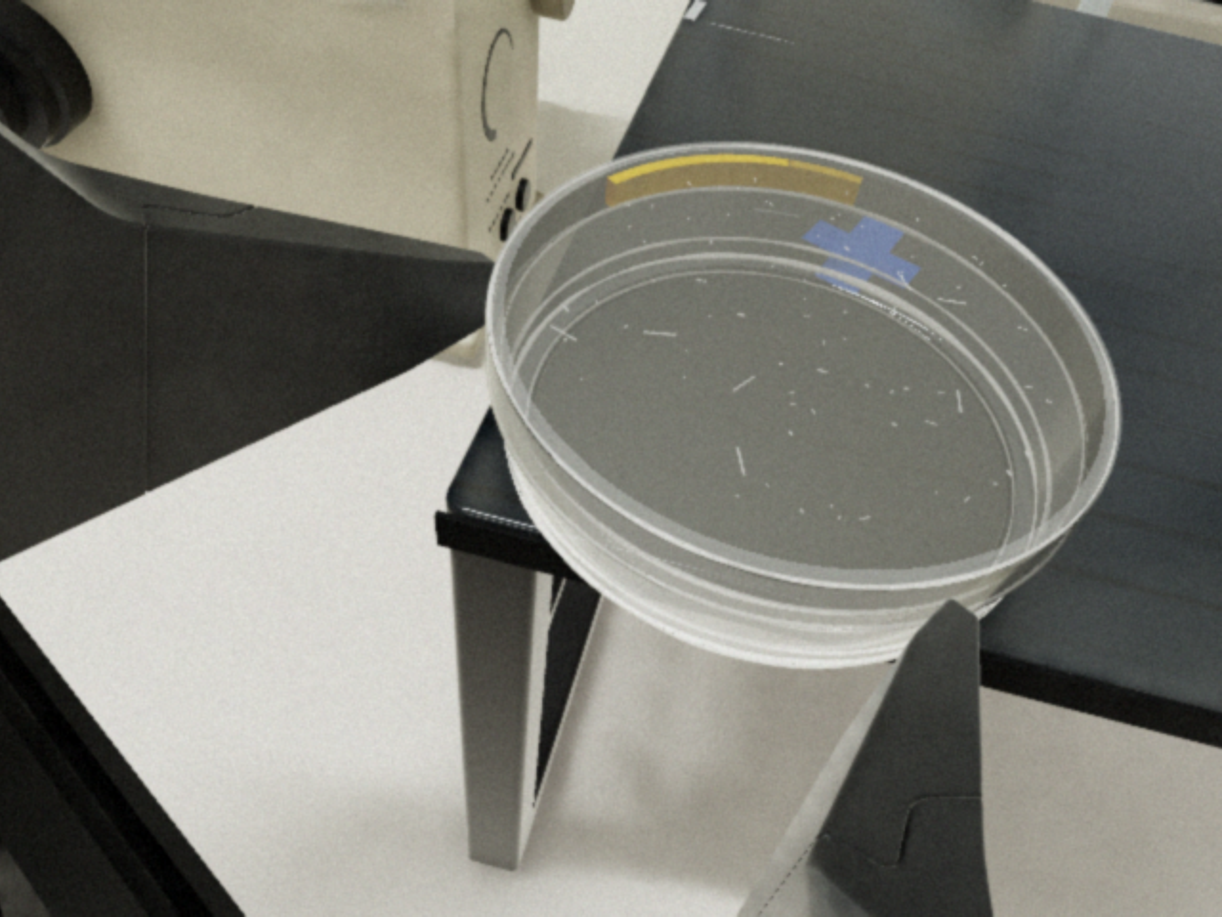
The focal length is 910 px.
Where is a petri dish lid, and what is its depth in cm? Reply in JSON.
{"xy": [884, 390], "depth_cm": 12.6}
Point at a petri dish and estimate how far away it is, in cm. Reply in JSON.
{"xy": [737, 625], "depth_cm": 11.1}
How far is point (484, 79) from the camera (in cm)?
29.5
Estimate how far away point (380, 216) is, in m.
0.312
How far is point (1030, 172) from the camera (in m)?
0.212
